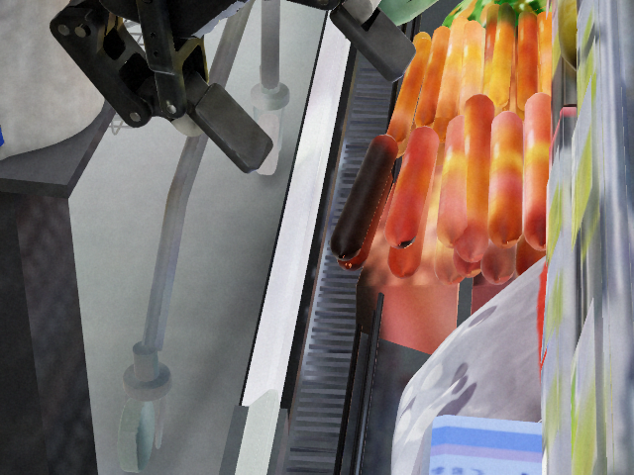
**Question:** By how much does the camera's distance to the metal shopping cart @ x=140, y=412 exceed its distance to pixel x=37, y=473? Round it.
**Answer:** 1 foot

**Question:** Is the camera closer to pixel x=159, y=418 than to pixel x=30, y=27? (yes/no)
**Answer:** No

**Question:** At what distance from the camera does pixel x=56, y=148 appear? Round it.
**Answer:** 4 feet

